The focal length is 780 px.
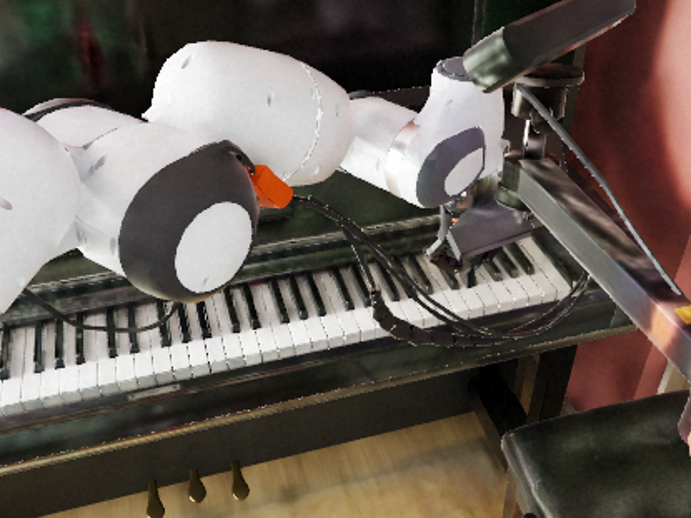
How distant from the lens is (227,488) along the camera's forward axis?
1773 millimetres

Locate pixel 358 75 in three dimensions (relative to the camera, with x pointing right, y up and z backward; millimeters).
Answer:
(21, 277, -1197)

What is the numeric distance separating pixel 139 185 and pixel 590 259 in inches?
11.77

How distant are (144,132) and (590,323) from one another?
2.702 ft

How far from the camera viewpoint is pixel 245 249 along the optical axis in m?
0.565

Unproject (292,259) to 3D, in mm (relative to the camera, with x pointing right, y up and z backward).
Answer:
(-79, -1, -1177)

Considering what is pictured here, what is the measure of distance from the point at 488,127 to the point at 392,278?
13.92 inches

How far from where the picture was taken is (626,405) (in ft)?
4.303

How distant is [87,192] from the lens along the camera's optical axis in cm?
54.6

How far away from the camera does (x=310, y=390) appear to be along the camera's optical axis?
1.097 meters

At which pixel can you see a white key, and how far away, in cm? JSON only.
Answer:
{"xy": [72, 378], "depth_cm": 103.2}

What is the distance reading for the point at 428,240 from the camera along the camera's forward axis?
4.010ft

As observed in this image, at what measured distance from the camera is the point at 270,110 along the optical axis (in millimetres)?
611

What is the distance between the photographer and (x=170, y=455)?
1705mm

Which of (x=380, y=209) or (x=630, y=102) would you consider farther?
(x=630, y=102)

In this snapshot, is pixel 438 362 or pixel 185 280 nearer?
pixel 185 280

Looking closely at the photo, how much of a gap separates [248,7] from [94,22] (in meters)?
0.203

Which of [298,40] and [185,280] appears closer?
[185,280]
